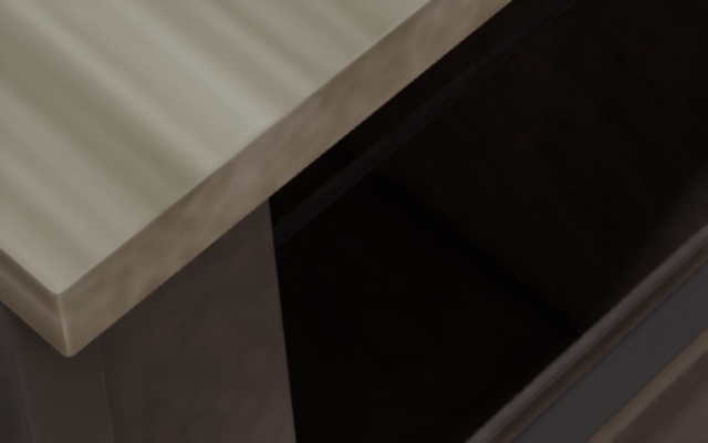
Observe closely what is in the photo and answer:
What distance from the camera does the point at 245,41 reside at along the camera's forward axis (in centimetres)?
33.2

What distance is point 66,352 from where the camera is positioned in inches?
12.51

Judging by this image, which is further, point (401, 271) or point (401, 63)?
point (401, 271)

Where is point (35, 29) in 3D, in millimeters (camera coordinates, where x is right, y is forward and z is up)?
(-44, 333, 26)

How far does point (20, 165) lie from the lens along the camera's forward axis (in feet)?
1.047

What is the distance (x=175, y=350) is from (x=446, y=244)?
42.6 cm

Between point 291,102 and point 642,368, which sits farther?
point 642,368

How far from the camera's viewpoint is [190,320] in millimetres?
412

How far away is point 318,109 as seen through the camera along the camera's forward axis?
330mm

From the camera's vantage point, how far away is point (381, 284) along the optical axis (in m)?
0.826

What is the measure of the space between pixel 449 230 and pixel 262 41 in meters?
0.510

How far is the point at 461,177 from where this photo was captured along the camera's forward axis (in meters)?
0.810

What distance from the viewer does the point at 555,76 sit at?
72.9cm

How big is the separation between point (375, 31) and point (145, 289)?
0.048m

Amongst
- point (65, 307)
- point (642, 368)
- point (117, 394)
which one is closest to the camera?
point (65, 307)

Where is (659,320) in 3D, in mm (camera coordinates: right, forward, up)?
(72, 570, -23)

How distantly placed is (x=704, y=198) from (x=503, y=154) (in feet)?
0.295

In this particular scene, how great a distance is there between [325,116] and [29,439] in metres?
0.067

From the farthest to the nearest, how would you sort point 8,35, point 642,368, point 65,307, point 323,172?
point 323,172, point 642,368, point 8,35, point 65,307

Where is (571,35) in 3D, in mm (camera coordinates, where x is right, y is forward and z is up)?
(64, 709, 54)

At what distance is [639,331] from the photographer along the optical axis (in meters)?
0.568

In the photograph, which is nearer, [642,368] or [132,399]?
[132,399]

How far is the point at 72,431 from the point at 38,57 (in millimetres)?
61
